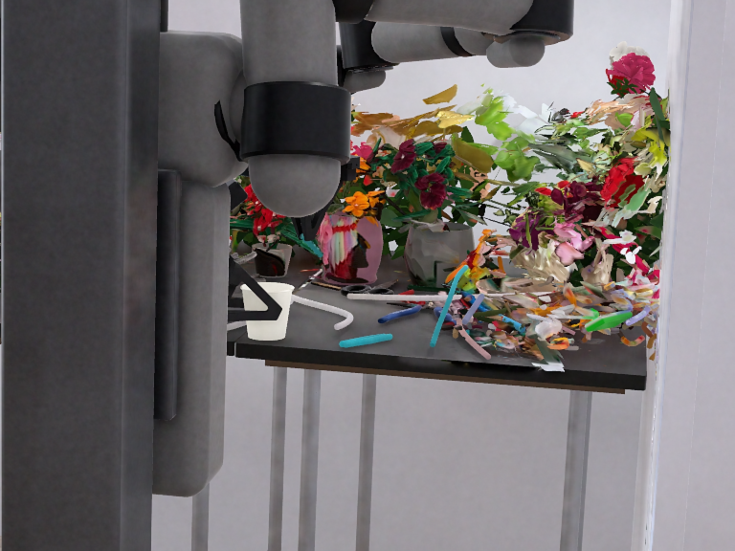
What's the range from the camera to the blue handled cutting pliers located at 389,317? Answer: about 6.2 ft
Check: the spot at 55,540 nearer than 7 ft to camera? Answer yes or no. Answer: yes
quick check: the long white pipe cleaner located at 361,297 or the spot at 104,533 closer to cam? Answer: the spot at 104,533
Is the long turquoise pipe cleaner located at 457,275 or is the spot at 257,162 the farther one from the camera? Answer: the long turquoise pipe cleaner located at 457,275
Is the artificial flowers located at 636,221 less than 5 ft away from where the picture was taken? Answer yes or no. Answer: no
